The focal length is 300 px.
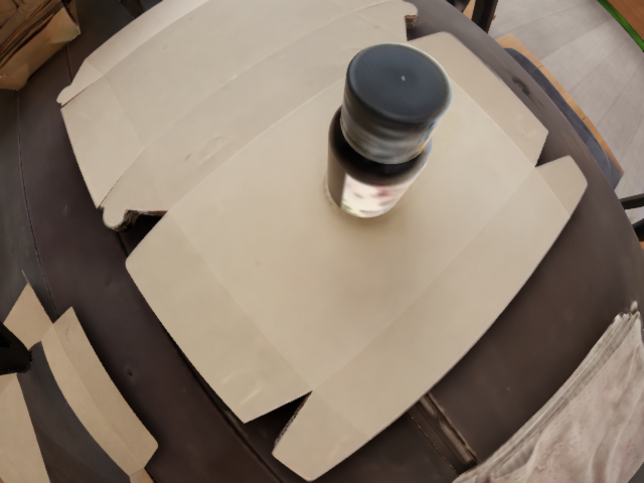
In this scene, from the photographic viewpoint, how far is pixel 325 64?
0.18m

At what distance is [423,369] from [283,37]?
228 mm

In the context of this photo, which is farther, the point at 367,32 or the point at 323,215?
the point at 367,32

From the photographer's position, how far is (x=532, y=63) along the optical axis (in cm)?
49.7

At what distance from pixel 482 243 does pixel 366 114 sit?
0.375 feet

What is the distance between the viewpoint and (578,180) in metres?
0.16

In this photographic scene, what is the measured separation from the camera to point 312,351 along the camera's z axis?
0.15 m

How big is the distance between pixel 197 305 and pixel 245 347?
0.03m

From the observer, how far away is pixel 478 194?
15.9 centimetres

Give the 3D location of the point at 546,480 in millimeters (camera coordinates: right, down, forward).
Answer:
(158, 168, 124)

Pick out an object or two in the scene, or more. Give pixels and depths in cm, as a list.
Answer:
- brown cardboard sheet (111,426): 14.7 cm
- chair (506,42): 51.5 cm

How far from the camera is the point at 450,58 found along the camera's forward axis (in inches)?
6.94

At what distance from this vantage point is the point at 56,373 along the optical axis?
155 mm

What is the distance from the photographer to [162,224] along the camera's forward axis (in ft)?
0.52

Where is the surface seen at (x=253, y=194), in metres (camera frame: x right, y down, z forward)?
(-0.037, -0.025, 0.160)

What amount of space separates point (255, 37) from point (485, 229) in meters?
0.20

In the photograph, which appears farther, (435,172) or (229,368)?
(435,172)

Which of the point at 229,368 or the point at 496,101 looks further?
the point at 496,101
